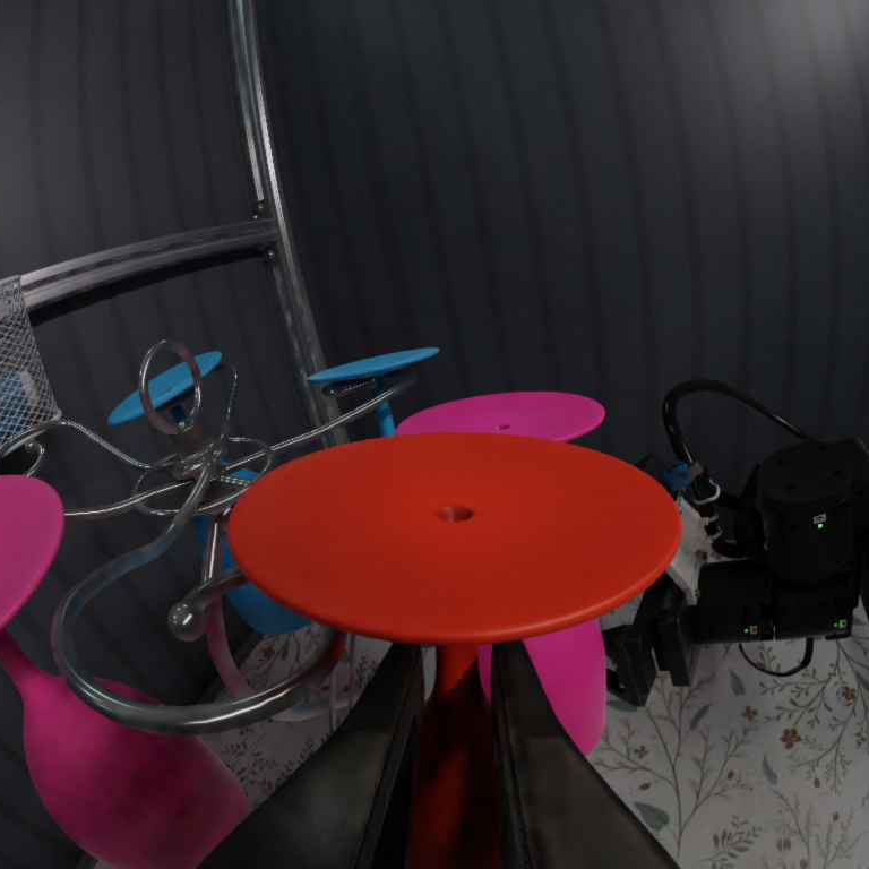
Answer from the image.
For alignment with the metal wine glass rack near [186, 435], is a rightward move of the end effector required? No.
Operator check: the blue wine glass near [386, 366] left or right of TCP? left
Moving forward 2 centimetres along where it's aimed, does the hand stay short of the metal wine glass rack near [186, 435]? Yes.
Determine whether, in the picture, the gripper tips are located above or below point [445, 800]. Above.
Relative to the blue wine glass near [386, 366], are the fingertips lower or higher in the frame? Lower.
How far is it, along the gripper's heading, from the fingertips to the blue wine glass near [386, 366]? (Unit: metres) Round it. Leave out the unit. 0.14
